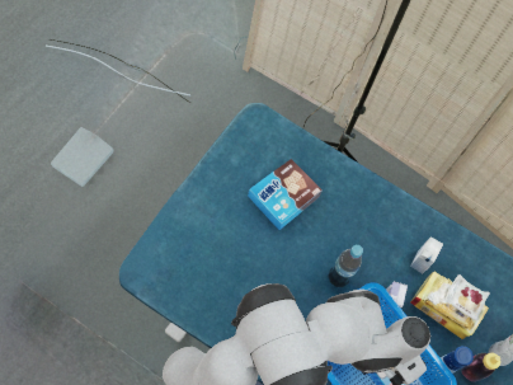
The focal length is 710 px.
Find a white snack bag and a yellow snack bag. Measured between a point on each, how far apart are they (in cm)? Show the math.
White snack bag: at (467, 301), depth ≈ 186.0 cm
Yellow snack bag: at (438, 295), depth ≈ 188.7 cm
Gap across the image ≈ 7.1 cm
Depth gap = 188.7 - 186.0 = 2.7 cm
Total distance = √(gap across the image² + depth gap²) = √(7.1² + 2.7²) = 7.6 cm
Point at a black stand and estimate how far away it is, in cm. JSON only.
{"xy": [359, 107], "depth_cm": 243.5}
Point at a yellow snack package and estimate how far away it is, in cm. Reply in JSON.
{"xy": [442, 319], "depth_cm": 194.4}
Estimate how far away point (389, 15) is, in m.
2.356
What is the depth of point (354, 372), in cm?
188.5
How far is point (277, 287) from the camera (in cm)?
124.7
